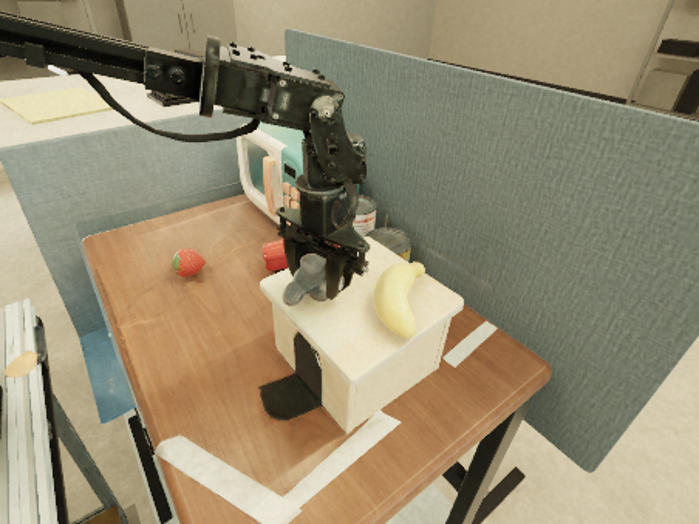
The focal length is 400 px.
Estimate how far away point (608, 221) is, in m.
0.361
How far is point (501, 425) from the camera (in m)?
0.483
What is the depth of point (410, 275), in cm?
37.7
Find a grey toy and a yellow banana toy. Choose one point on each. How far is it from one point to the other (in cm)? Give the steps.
Grey toy: at (314, 268), depth: about 36.2 cm
Yellow banana toy: at (390, 280), depth: about 36.4 cm
Offset in the image plane: about 7.0 cm
Depth offset = 36.4 - 36.2 = 0.2 cm
Total distance = sqrt(offset in the image plane^2 + depth offset^2) = sqrt(7.0^2 + 0.2^2) = 7.0 cm
